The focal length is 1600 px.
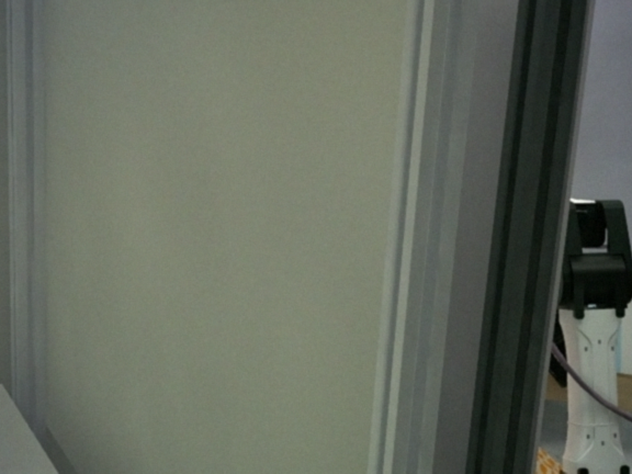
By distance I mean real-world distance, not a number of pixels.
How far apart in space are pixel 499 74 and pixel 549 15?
147 mm

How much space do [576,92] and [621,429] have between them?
112.6 centimetres

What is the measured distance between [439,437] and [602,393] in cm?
36.3

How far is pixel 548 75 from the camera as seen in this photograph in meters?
1.27

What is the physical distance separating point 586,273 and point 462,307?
400 millimetres

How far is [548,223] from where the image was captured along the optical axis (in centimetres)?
132.8

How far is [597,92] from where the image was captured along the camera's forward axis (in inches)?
104.43

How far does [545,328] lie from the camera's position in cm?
137.2

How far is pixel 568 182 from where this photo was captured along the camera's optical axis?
1316mm

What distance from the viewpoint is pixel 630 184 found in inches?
108.71

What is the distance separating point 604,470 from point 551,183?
65.0 centimetres

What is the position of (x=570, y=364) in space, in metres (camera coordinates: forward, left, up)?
(1.894, -0.301, -0.151)

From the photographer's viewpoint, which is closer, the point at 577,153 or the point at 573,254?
the point at 573,254

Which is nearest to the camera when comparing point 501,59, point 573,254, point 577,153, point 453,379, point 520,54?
point 520,54

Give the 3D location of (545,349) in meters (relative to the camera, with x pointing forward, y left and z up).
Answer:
(1.376, -0.198, -0.097)

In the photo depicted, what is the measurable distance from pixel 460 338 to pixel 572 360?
16.26 inches

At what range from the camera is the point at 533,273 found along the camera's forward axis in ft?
4.44

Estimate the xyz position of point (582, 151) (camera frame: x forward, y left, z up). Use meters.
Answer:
(2.686, -0.447, 0.143)

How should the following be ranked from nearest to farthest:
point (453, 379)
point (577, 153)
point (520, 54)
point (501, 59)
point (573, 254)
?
point (520, 54) < point (501, 59) < point (453, 379) < point (573, 254) < point (577, 153)

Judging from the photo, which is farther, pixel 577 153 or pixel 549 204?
pixel 577 153

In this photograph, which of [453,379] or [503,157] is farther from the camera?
[453,379]

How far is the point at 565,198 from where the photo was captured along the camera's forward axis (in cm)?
132.1

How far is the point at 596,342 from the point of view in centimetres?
186.2
